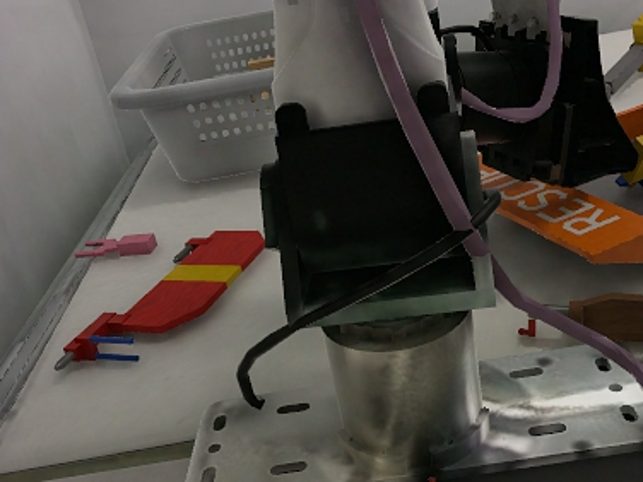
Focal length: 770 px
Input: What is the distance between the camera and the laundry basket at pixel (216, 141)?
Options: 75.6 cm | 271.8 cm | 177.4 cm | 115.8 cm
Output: 75.6 cm
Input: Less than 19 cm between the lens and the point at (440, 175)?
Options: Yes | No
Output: No
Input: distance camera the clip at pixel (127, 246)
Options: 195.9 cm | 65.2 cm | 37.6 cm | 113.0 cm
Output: 65.2 cm
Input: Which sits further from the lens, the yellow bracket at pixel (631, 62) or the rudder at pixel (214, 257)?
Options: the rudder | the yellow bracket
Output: the yellow bracket
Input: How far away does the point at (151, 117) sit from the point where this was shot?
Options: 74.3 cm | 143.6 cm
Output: 74.3 cm
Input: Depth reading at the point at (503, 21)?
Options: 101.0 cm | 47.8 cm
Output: 47.8 cm
